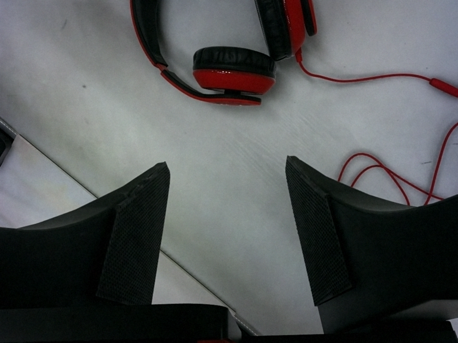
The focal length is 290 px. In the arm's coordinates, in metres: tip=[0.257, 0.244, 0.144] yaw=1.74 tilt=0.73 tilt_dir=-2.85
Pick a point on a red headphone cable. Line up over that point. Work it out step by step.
Red headphone cable: at (432, 186)
Spot straight below the gripper: (253, 110)
Offset right in the image ≈ 0.209 m
Offset up in the image ≈ -0.098 m
Image right, in the arm's axes = (cos(yaw), sin(yaw)) = (cos(1.74), sin(1.74)) = (-0.168, 0.986)
Image up, in the arm's axes = (-sin(yaw), cos(yaw)) = (-0.986, -0.168)
Move = offset right × image right + offset up × image up = 0.209 × (-0.168, 0.986) + (-0.098) × (-0.986, -0.168) = (0.062, 0.223) m
Goal = tip + move = (0.257, 0.244) + (0.062, 0.223) = (0.319, 0.467) m
Distance to move = √(0.062² + 0.223²) = 0.231 m
Lined up to begin with (within 0.02 m)? 0.231 ≥ 0.02, so no
